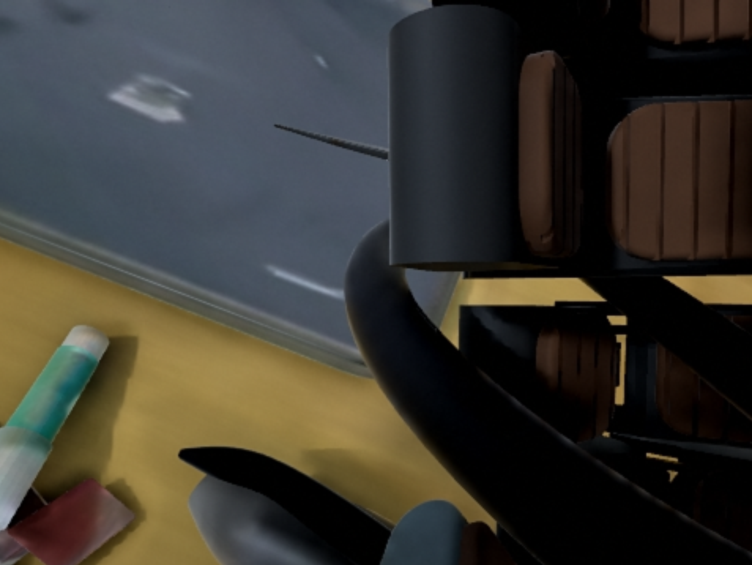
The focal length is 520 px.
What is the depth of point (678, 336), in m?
0.066
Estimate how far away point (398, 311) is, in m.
0.047
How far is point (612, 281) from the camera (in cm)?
7.8
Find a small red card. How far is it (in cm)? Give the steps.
Location: (57, 531)
Edge pixels: (52, 500), (92, 552)
Size in pixels = sqrt((92 - 52)**2 + (552 - 500)**2) = 66 px
Physical size ~ 2.9 cm
Distance from the camera = focal length * physical size / size in pixels = 520 * 2.9 / 66 = 22.8 cm
